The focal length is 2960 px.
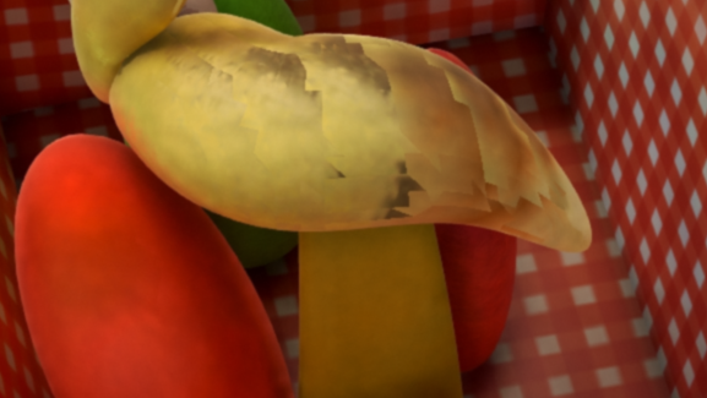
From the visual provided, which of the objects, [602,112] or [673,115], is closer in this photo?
[673,115]

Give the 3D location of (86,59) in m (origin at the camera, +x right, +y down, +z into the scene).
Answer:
(-0.051, -0.027, 0.567)

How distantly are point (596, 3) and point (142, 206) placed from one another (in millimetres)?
138

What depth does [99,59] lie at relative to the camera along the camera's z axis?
56.3cm

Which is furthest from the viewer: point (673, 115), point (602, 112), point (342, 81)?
point (602, 112)

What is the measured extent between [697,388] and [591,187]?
0.211ft

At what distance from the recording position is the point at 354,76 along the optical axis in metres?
0.535

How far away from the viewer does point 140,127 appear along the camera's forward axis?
21.73 inches

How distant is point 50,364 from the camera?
560 mm

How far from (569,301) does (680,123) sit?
58 mm

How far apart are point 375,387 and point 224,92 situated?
8.6cm

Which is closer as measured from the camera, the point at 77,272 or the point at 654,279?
the point at 77,272

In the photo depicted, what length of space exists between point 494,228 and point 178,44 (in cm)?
6.9

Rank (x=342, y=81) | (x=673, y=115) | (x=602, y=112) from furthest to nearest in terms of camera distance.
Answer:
(x=602, y=112), (x=673, y=115), (x=342, y=81)

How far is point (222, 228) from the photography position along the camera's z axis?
0.634 meters

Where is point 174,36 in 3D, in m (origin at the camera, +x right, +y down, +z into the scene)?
(-0.034, -0.031, 0.556)

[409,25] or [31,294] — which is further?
[409,25]

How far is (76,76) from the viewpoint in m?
0.677

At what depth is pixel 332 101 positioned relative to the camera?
1.748 ft

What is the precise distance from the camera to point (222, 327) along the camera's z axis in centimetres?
57.0

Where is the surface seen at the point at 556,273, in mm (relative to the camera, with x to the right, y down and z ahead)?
(45, 17, 657)

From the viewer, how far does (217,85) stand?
1.769ft

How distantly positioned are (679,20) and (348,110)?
0.336 ft
